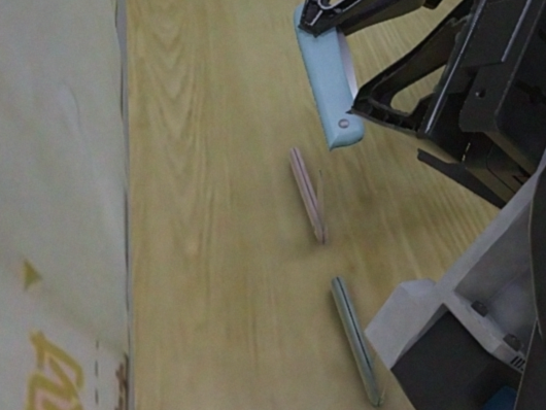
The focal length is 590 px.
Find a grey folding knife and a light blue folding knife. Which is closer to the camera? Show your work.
Grey folding knife: at (376, 368), depth ≈ 35.8 cm
Light blue folding knife: at (335, 79), depth ≈ 30.2 cm
Depths: 30.2 < 35.8
Closer to the camera: light blue folding knife
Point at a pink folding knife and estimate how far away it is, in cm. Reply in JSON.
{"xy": [318, 209], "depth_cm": 44.0}
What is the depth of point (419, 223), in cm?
46.1
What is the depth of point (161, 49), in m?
0.636
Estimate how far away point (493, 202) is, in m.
0.240
